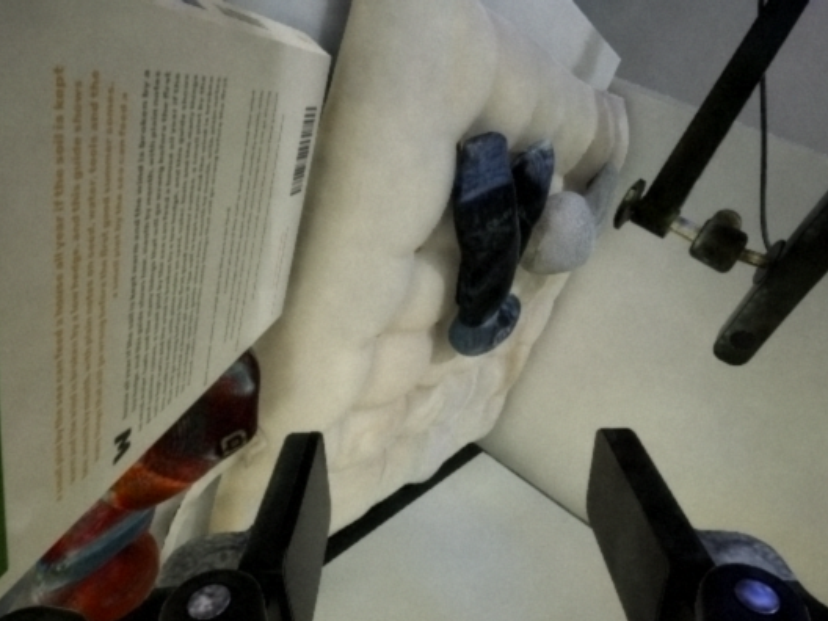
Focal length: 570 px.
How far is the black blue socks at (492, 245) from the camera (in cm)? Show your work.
Physical span ≈ 14.5 cm
Edge pixels: (474, 355), (508, 151)
Apparent span = √((508 - 474)² + (355 - 151)²) = 207 px
Depth = focal length × physical span / apparent span = 570 × 14.5 / 207 = 39.9 cm
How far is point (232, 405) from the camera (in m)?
0.268
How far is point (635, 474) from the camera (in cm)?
9.6
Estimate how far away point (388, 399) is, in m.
0.415
